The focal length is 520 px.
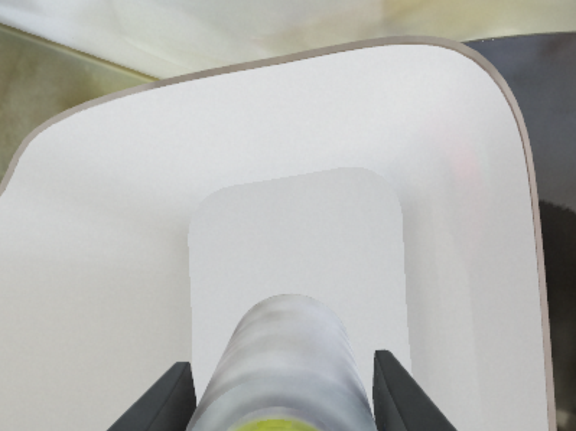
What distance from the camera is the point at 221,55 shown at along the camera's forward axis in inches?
28.20

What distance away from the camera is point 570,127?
0.851 ft

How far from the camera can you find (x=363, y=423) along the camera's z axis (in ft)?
0.315

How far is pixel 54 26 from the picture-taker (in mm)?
935

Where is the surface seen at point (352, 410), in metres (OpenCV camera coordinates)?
(0.012, 0.036, 0.096)

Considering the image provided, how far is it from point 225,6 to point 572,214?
15.63 inches

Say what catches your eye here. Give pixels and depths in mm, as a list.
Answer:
- white thread spool (276,427): 88 mm

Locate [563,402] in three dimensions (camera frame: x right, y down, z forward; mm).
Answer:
(138, 94, 257)

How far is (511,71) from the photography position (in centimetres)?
26.1

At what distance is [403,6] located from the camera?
38.6 centimetres

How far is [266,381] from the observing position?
0.097m

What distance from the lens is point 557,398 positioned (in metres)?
0.257
